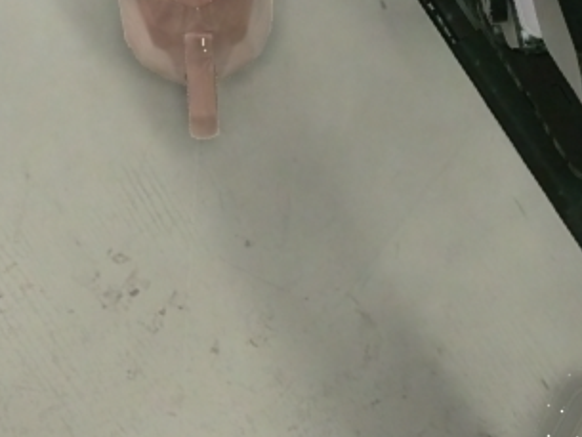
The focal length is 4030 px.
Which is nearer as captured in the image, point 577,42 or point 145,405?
point 577,42

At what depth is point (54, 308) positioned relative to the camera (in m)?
2.174

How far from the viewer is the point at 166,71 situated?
2.186m

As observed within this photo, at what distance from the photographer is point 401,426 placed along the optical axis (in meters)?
2.161

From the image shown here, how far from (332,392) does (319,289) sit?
0.187 ft

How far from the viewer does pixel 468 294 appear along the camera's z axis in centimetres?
217.7

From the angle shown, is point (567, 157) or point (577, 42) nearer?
point (577, 42)

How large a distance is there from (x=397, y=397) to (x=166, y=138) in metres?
0.190

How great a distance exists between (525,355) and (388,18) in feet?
0.663

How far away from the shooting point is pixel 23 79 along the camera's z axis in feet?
7.230

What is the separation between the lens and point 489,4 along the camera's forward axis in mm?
2067

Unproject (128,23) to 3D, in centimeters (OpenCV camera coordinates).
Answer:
(-8.7, -10.5, 217.0)

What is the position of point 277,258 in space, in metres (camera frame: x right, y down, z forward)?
(-0.007, 0.022, 2.181)

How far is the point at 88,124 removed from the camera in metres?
2.198

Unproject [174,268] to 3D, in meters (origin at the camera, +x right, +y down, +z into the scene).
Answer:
(-0.063, 0.027, 2.180)

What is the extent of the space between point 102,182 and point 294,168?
0.105m

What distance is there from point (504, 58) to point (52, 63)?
24.7 cm

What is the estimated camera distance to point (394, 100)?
7.225 ft

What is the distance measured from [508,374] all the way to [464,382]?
0.078ft

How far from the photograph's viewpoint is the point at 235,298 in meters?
2.176
